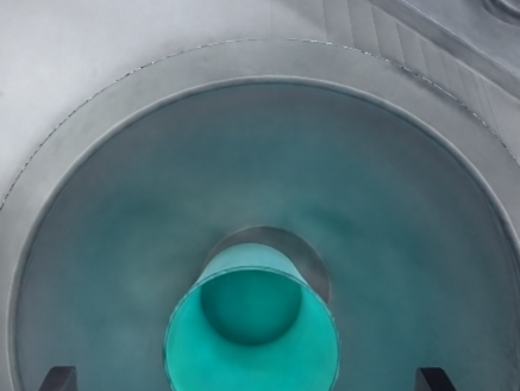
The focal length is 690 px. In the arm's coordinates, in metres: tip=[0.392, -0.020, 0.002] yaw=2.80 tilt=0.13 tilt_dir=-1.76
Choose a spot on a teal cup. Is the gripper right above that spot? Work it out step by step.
Teal cup: pixel (258, 380)
Spot straight below the gripper: (248, 315)
Gap right in the image ~ 0.004 m
Gap up in the image ~ -0.014 m
Image right, in the arm's axes = (cos(yaw), sin(yaw)) = (cos(2.80), sin(2.80)) = (-0.942, 0.335)
Image up, in the arm's axes = (-sin(yaw), cos(yaw)) = (-0.335, -0.942)
Move = gap right * image right + gap up * image up = 0.004 * (-0.942, 0.335) + (-0.014) * (-0.335, -0.942) = (0.001, 0.015) m
Goal = tip + move = (0.392, -0.020) + (0.001, 0.015) = (0.393, -0.005) m
Length of the move = sqrt(0.001**2 + 0.015**2) = 0.015 m
Lined up (within 0.02 m)? 0.015 < 0.02, so yes
